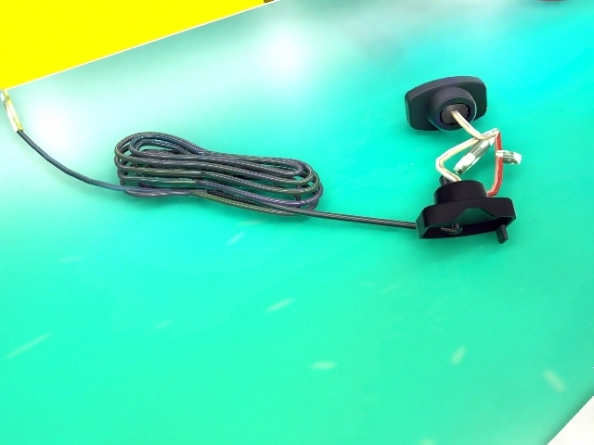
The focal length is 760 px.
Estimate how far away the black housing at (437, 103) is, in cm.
48.5
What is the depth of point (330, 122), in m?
0.502
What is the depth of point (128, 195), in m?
0.458
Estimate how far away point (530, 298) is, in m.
0.394
